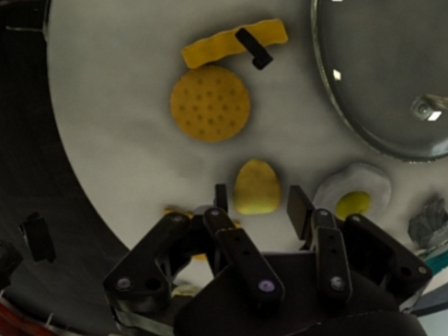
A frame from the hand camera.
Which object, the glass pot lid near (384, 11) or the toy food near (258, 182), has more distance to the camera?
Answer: The toy food is the more distant one.
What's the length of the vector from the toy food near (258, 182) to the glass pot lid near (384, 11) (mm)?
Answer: Somewhere around 129mm.
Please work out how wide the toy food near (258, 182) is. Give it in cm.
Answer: That'd be about 3.1cm.
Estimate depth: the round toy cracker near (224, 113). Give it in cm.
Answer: It's roughly 13.9cm from the lens.
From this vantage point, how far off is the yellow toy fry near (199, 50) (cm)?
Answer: 11.0cm.
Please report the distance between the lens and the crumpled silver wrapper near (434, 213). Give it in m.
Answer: Roughly 0.160m from the viewpoint.
